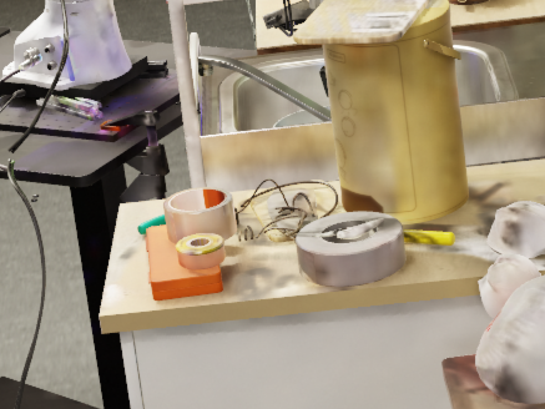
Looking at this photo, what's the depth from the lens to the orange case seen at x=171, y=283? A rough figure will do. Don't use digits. three hundred fifty-seven centimetres
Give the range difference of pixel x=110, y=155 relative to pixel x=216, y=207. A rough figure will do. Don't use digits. seventy-one centimetres
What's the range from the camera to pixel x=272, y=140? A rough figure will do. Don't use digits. three hundred ninety-seven centimetres
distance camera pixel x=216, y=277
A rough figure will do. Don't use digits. three hundred fifty-seven centimetres
